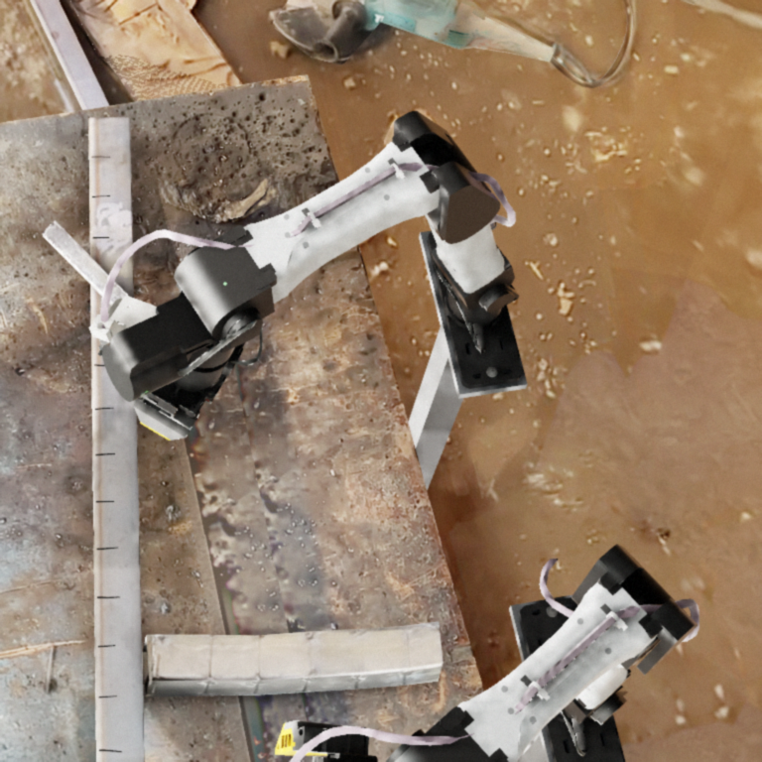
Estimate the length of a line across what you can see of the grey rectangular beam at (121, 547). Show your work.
True span ≈ 4.7 cm
Edges: (94, 548), (139, 547)
Span in pixels = √((139 - 94)² + (548 - 547)²) = 45 px
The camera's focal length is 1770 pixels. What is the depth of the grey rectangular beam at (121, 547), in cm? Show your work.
Distance from the camera = focal length · true span / span in pixels = 1770 · 4.7 / 45 = 184.9 cm
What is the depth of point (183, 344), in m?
1.576
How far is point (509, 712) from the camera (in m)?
1.369
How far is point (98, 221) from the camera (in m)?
1.985
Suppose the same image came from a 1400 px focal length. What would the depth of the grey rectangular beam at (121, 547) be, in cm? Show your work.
Distance from the camera = focal length · true span / span in pixels = 1400 · 4.7 / 45 = 146.2 cm
